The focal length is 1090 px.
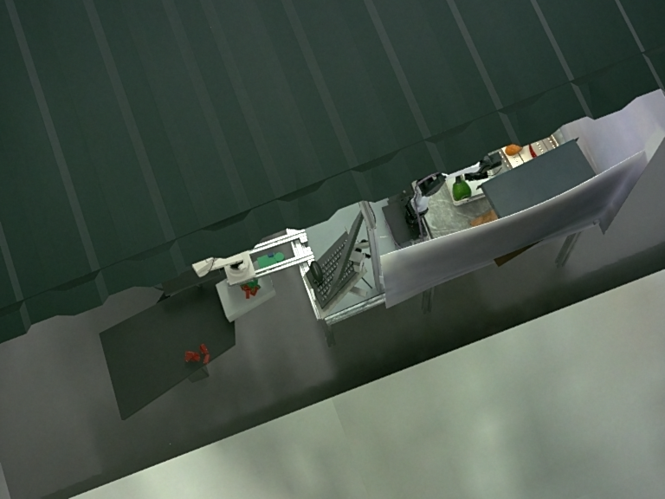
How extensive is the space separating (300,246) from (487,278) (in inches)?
45.05

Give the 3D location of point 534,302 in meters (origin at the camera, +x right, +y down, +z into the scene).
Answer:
(1.004, 0.264, 5.408)

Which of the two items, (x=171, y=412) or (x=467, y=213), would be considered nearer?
(x=467, y=213)

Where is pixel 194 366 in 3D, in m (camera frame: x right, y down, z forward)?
(-0.613, 0.517, 4.833)

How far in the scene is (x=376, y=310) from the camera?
5.442 metres

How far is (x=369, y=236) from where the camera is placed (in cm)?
389.8

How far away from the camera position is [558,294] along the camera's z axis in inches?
213.14

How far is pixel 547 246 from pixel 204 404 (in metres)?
1.884

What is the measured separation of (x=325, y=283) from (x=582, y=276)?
1.672m

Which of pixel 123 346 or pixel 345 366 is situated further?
pixel 345 366

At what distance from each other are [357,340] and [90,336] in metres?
1.344

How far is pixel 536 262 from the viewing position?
5465 millimetres

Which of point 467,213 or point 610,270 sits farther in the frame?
point 610,270

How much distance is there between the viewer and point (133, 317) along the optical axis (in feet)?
16.114

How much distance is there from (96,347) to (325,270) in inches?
64.36

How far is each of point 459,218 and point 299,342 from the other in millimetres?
1140

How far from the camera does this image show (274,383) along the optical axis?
5.367 m

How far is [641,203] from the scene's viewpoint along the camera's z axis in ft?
18.118

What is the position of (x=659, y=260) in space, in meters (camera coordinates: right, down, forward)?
(1.631, 0.054, 5.434)

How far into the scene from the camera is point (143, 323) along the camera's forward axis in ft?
16.080

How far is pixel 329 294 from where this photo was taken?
4.122m
